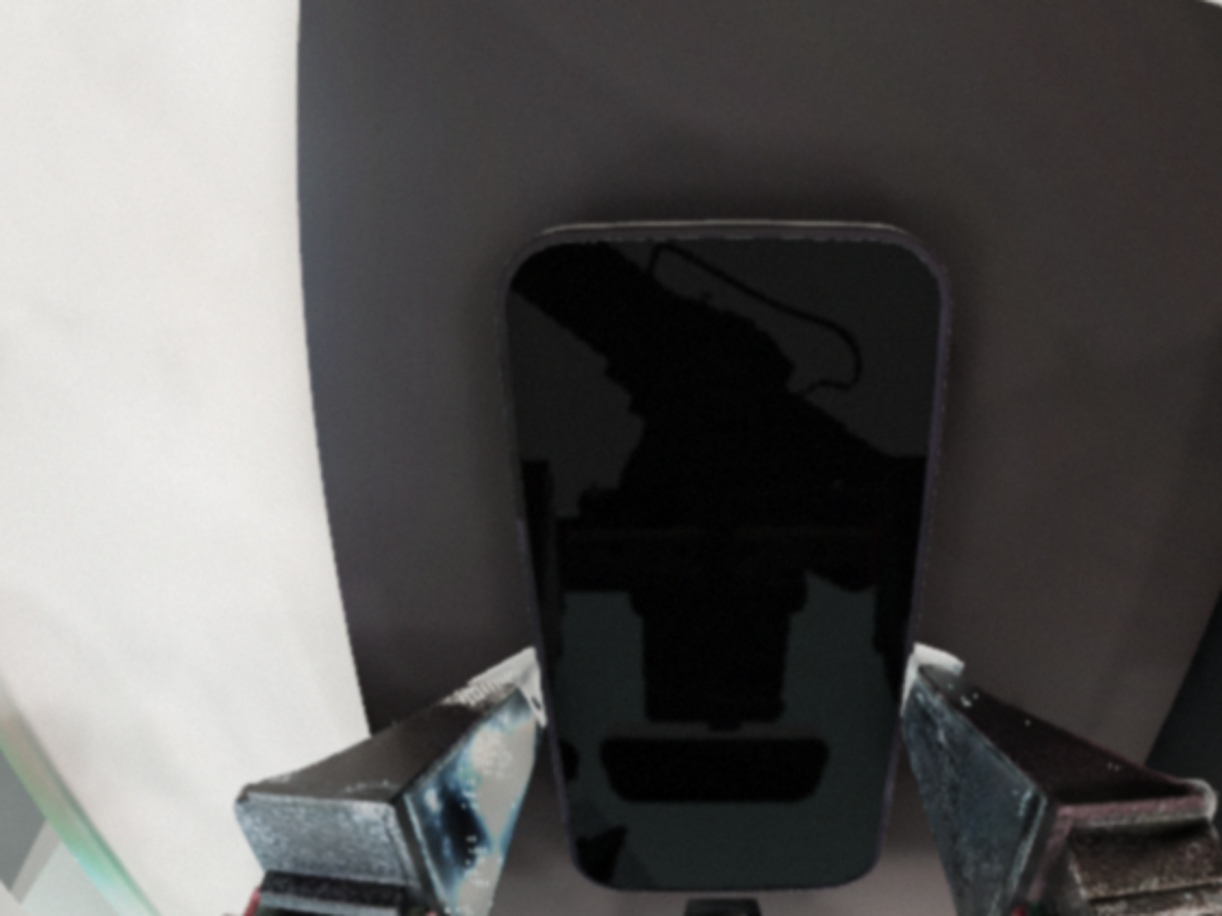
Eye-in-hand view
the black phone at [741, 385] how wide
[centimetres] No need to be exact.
Roughly 8 centimetres
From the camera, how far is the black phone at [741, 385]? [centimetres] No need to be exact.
Roughly 14 centimetres
